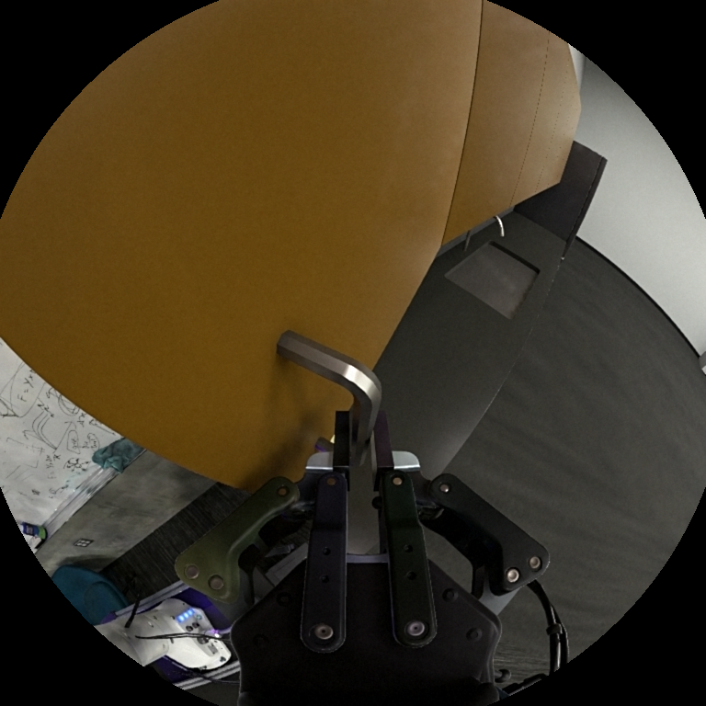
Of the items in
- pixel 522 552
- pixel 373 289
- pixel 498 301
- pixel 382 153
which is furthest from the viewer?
pixel 498 301

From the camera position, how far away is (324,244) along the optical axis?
3.35 inches

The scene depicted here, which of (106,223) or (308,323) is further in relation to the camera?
(308,323)

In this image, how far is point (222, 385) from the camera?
0.066 m

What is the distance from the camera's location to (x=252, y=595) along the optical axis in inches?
2.45

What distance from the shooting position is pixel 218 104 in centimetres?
2.7

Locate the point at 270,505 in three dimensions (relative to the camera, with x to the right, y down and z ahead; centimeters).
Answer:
(-3.0, 5.5, 8.0)

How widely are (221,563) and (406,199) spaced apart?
8.08 inches

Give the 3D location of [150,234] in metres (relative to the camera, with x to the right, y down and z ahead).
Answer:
(-0.034, -0.020, 0.031)

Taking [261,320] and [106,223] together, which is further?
[261,320]

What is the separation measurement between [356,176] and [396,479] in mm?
116

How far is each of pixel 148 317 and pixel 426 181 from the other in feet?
0.685

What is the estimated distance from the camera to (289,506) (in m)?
0.082

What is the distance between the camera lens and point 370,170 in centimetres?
8.8

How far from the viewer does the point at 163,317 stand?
0.134 ft

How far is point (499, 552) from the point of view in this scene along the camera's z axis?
0.194 ft

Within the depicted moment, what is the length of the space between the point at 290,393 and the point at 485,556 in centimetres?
11.0

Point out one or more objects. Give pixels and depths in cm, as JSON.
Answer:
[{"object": "teal cloth", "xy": [113, 454], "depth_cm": 56.7}]
